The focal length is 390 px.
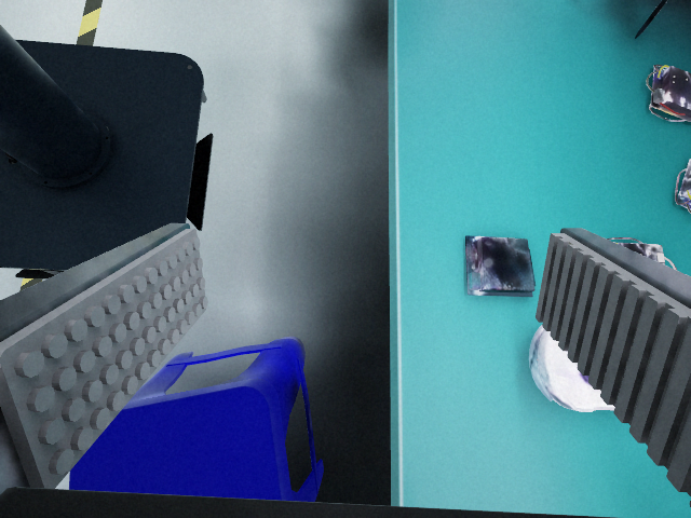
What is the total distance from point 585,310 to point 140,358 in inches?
3.30

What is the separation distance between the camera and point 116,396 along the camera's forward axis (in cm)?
6.3

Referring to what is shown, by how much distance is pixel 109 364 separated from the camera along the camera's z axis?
0.063 m

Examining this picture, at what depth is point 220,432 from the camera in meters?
0.539

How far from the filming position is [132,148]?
2.814ft

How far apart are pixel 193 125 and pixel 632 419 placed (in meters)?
0.963

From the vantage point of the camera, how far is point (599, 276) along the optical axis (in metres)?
0.070

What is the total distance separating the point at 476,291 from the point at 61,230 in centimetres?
84.4

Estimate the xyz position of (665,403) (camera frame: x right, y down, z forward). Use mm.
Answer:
(44, 20, 54)

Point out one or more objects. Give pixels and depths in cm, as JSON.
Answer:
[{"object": "dark electronic component", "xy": [513, 267], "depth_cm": 32.1}]

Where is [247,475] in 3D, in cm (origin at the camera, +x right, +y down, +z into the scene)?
(-13.2, 29.2, 52.9)

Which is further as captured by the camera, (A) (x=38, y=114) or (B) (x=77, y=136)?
(B) (x=77, y=136)

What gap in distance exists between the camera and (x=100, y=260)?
70mm

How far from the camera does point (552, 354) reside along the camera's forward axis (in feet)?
0.917

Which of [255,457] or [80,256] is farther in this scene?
[80,256]

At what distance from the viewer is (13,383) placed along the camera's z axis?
4.6 centimetres

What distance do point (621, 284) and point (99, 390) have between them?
8.4cm
